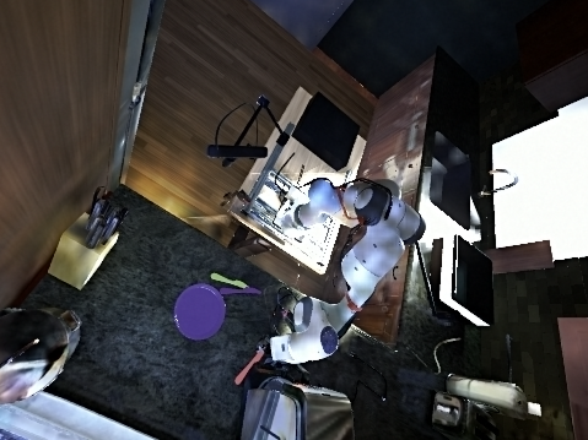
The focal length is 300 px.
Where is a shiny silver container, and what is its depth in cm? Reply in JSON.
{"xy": [7, 352], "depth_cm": 57.4}
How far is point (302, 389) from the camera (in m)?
0.83
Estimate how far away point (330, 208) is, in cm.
114.6
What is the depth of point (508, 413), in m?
1.26
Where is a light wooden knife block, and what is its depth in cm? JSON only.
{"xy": [84, 260], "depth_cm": 83.2}
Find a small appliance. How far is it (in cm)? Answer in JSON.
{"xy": [457, 414], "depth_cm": 127.9}
